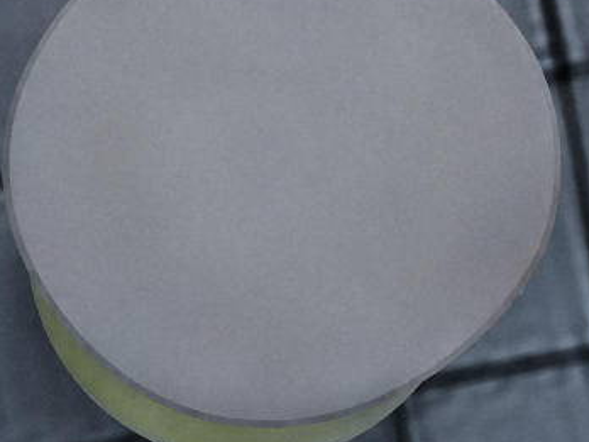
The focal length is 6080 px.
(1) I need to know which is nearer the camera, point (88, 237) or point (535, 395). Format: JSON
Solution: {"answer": "point (88, 237)"}
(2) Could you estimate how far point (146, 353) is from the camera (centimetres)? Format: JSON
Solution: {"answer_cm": 88.7}
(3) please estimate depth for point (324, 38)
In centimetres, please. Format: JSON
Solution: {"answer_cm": 89.5}
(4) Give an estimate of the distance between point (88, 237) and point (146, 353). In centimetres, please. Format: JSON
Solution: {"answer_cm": 1.9}
